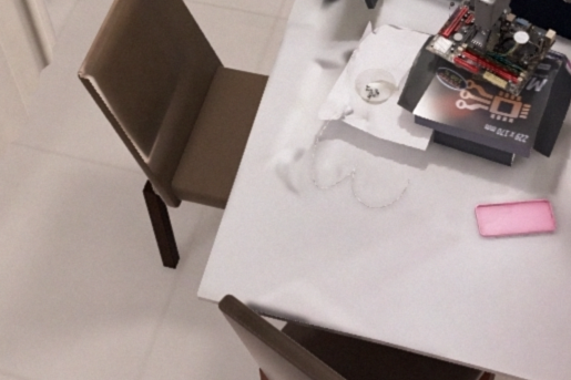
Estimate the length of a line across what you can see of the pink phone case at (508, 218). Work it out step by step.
Real size ≈ 16.4 cm
Endpoints: (476, 221), (553, 215)
Size in pixels = √((553 − 476)² + (221 − 215)²) = 77 px
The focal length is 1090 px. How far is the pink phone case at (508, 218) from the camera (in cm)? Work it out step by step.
Distance = focal length × real size / size in pixels = 1090 × 16.4 / 77 = 232.2 cm
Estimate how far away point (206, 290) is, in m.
2.304
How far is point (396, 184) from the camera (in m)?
2.432
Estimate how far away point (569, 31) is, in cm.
262.7
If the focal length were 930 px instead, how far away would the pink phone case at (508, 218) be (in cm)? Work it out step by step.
Distance = focal length × real size / size in pixels = 930 × 16.4 / 77 = 198.1 cm
